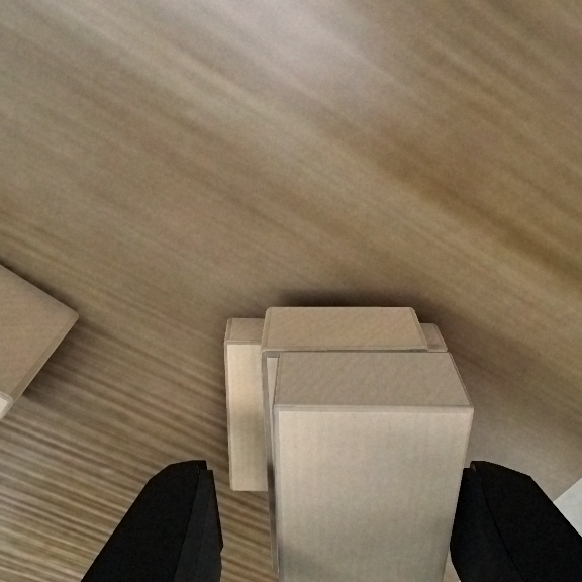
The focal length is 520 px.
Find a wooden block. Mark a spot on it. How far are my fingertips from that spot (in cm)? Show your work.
Where the fingertips would meet: pixel (337, 496), depth ≈ 10.0 cm
Wooden block: pixel (370, 498), depth ≈ 8.2 cm
Forward = object depth - fingertip depth = 8.2 - 10.0 = -1.8 cm
Right of the fingertips ≈ 0.4 cm
Down from the fingertips ≈ -0.7 cm
Distance = √(forward² + right² + down²) = √((-1.8)² + 0.4² + (-0.7)²) = 2.0 cm
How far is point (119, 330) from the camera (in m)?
0.115
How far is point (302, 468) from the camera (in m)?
0.079
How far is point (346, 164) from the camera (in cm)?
9.8
